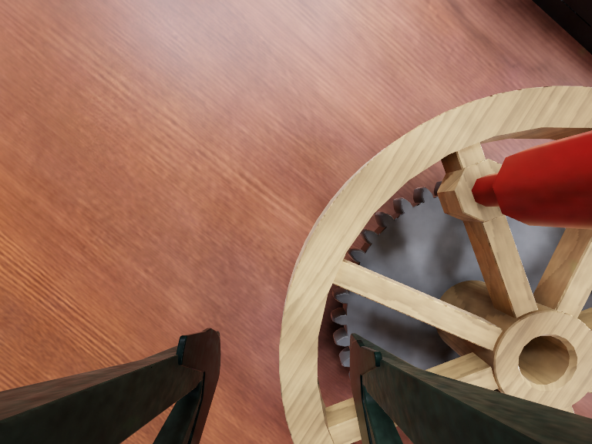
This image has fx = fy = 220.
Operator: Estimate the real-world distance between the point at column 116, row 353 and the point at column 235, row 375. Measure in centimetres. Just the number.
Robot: 6.0
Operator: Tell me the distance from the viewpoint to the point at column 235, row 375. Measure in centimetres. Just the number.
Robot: 10.8
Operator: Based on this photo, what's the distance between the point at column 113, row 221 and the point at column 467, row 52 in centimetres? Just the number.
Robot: 18.4
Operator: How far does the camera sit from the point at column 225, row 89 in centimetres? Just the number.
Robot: 10.0
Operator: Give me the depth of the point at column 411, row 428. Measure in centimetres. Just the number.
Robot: 3.4
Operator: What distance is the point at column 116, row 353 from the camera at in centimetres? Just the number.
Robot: 10.7
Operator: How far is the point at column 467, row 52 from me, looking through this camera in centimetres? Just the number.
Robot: 9.9
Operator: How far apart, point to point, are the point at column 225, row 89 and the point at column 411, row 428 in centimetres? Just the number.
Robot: 12.6
